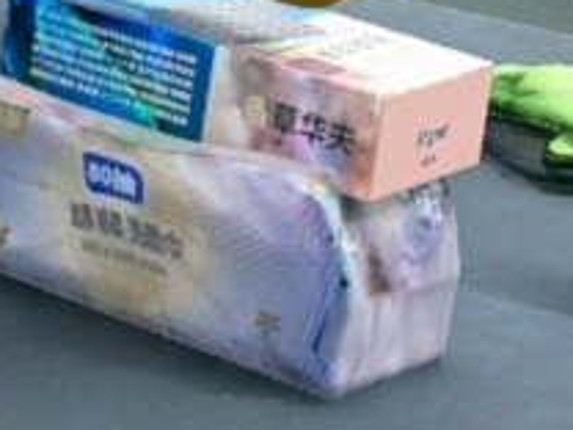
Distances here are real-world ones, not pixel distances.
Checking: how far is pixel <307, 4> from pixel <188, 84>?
0.09 m

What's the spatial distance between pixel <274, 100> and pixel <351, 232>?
0.07 m

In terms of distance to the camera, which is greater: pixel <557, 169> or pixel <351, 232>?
pixel <557, 169>

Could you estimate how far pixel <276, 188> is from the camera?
1.65 m

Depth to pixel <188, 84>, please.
1.70 m

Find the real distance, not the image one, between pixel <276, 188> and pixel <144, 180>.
0.07 m

